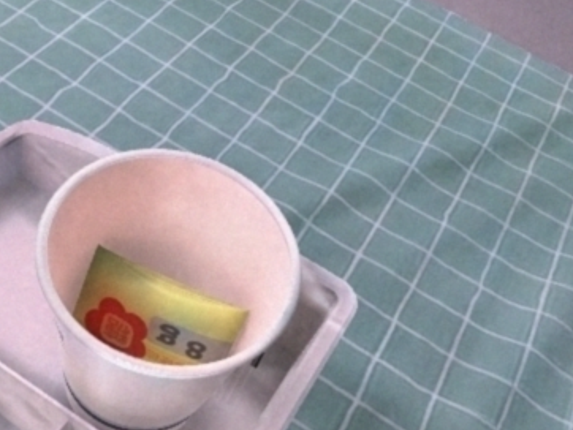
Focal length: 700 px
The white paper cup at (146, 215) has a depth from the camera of 231 millimetres.
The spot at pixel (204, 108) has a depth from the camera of 629 millimetres.
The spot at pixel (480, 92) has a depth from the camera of 757 millimetres.
